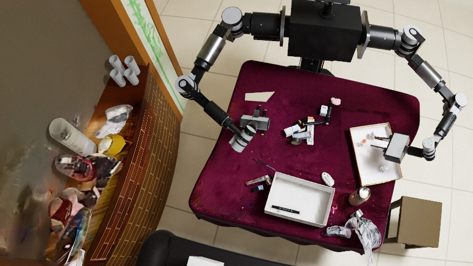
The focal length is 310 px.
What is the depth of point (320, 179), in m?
1.53
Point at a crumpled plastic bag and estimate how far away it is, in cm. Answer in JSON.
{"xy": [366, 226], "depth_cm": 132.4}
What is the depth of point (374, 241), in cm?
131.3
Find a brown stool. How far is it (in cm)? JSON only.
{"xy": [426, 216], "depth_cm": 172.0}
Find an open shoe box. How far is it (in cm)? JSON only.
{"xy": [305, 198], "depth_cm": 148.5}
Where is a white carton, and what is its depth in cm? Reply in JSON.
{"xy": [195, 264], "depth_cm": 142.3}
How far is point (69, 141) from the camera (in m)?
1.27
